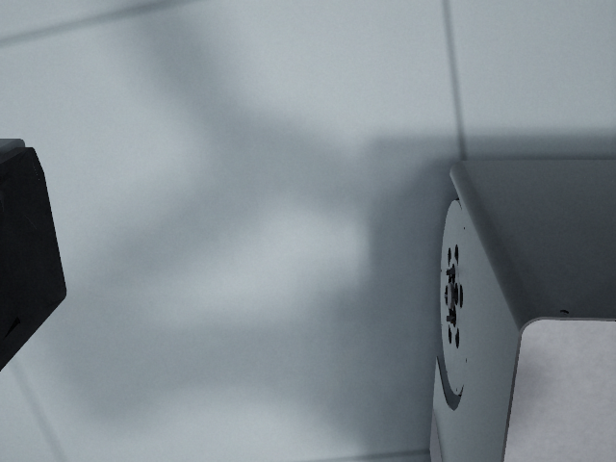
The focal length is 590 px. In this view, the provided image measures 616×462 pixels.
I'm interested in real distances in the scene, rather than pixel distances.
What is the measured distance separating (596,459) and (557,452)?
0.073ft

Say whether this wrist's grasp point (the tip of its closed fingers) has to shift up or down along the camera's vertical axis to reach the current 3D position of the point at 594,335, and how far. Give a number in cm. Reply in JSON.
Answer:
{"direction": "down", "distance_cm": 5.4}

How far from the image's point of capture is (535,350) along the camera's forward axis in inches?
12.16

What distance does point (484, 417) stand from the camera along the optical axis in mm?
387

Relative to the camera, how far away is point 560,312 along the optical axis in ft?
1.004

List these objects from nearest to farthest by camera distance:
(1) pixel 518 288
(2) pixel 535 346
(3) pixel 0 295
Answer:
1. (3) pixel 0 295
2. (2) pixel 535 346
3. (1) pixel 518 288

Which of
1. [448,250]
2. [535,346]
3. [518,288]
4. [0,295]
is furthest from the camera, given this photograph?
[448,250]

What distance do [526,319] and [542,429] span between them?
7.3cm

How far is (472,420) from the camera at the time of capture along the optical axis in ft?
1.410

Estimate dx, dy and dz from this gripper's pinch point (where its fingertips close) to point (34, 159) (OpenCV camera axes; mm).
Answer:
(-44, -10, -1)

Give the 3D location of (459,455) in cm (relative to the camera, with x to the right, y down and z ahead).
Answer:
(12.5, 18.5, 48.2)

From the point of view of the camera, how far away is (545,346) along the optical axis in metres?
0.307

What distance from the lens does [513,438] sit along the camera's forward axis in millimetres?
334

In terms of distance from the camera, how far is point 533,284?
0.330 m

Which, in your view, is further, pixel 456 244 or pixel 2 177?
pixel 456 244

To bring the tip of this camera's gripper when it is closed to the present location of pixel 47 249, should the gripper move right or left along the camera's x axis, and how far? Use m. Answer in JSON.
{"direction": "left", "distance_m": 0.044}

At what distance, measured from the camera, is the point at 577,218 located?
1.350ft

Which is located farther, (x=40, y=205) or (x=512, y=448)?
(x=512, y=448)

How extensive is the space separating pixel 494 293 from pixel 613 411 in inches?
3.54

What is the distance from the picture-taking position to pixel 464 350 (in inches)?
19.13

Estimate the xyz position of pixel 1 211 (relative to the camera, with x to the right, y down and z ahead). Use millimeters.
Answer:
(-38, -2, 72)

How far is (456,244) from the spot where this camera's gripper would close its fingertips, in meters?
0.470

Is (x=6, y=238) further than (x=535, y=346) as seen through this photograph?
No

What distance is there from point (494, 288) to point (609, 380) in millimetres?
81

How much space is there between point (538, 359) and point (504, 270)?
61mm

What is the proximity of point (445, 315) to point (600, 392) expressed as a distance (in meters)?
0.283

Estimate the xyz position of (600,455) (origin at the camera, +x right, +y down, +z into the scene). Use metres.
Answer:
(0.167, 0.128, 0.334)
